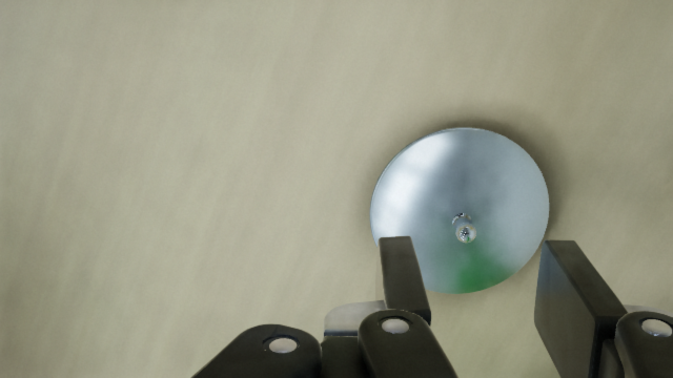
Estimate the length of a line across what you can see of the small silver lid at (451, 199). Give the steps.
Real span ≈ 5.0 cm
Opposite edges: (397, 153), (526, 263)
Span in pixels = √((526 − 397)² + (263 − 153)²) = 170 px
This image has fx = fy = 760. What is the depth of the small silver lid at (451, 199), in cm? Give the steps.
Distance = focal length × real span / span in pixels = 760 × 5.0 / 170 = 22.4 cm
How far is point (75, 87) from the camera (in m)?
0.21
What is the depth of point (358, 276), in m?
0.23
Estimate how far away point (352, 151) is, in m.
0.22
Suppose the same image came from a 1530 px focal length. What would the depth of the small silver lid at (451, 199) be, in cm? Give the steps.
Distance = focal length × real span / span in pixels = 1530 × 5.0 / 170 = 45.0 cm
